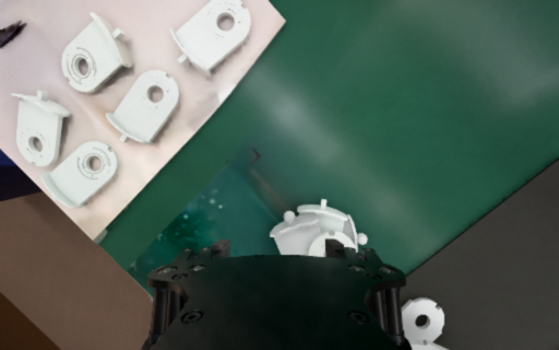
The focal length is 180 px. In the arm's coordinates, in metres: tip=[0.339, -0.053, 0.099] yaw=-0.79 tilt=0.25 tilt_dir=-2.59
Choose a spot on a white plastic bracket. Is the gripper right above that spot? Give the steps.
White plastic bracket: at (292, 233)
Spot straight below the gripper: (283, 210)
Offset right in the image ≈ 0.012 m
Offset up in the image ≈ -0.019 m
Image right, in the arm's axes = (cos(yaw), sin(yaw)) = (cos(-0.79), sin(-0.79)) = (0.704, -0.710)
Image up, in the arm's axes = (-sin(yaw), cos(yaw)) = (0.710, 0.704)
Move = offset right × image right + offset up × image up = 0.012 × (0.704, -0.710) + (-0.019) × (0.710, 0.704) = (-0.005, -0.022) m
New position = tip + move = (0.339, -0.053) + (-0.005, -0.022) = (0.334, -0.075) m
Length of the move = √((-0.005)² + (-0.022)²) = 0.023 m
Lined up (within 0.02 m)? 0.023 ≥ 0.02, so no
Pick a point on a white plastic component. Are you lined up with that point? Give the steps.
White plastic component: at (110, 54)
Spot straight below the gripper: (283, 210)
Offset right in the image ≈ -0.197 m
Offset up in the image ≈ 0.187 m
Image right, in the arm's axes = (cos(yaw), sin(yaw)) = (cos(-0.79), sin(-0.79)) = (0.704, -0.710)
Image up, in the arm's axes = (-sin(yaw), cos(yaw)) = (0.710, 0.704)
Move = offset right × image right + offset up × image up = -0.197 × (0.704, -0.710) + 0.187 × (0.710, 0.704) = (-0.006, 0.272) m
New position = tip + move = (0.339, -0.053) + (-0.006, 0.272) = (0.333, 0.219) m
Length of the move = √((-0.006)² + 0.272²) = 0.272 m
Lined up (within 0.02 m)? 0.272 ≥ 0.02, so no
